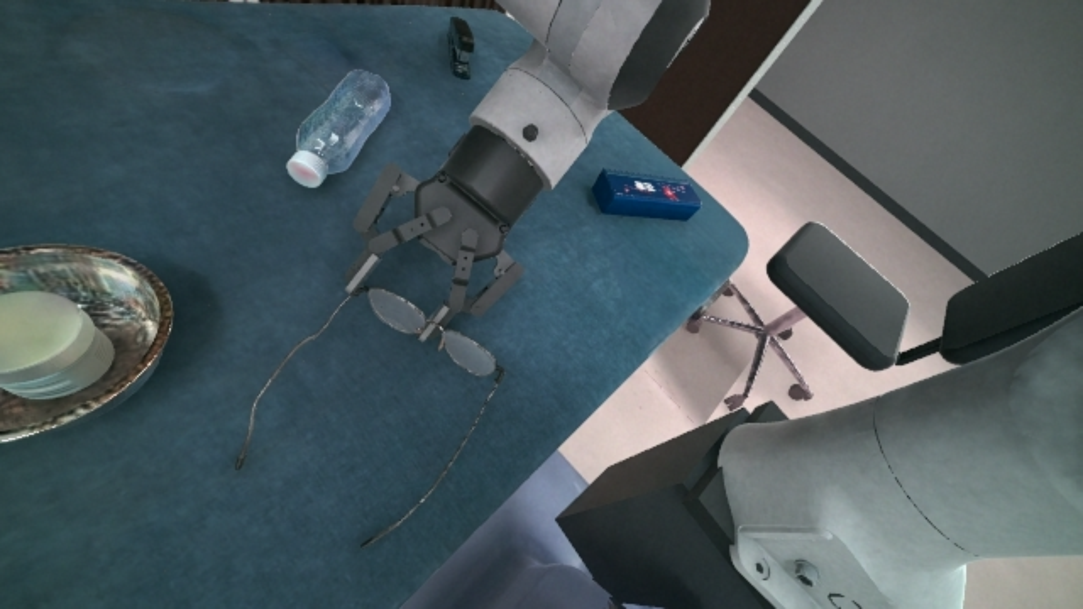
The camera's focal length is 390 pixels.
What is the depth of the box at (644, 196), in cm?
59.0
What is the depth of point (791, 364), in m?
1.559
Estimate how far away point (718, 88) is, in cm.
143.1
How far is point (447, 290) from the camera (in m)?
0.400
